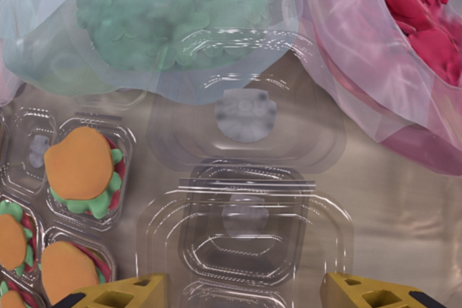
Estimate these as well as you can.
Measured sideways from the fingers, the position of the foam burger at pixel x=10, y=244 is 20.2 centimeters left.
